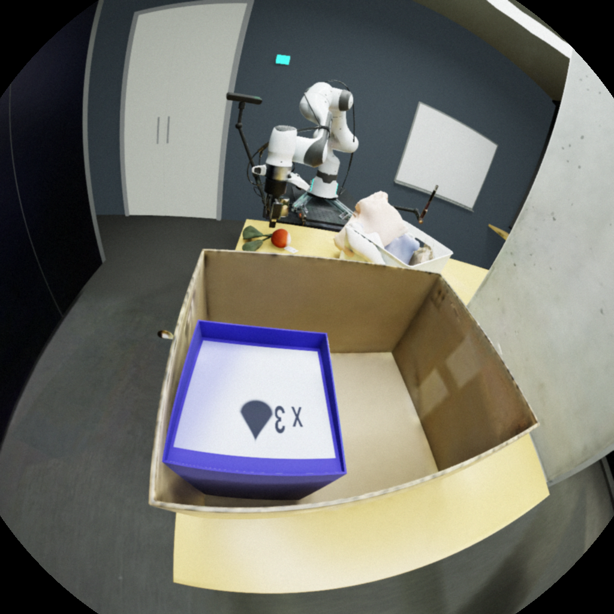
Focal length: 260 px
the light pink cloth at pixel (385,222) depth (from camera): 821 millimeters
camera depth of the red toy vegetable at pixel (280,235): 903 millimeters
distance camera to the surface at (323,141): 732 millimeters
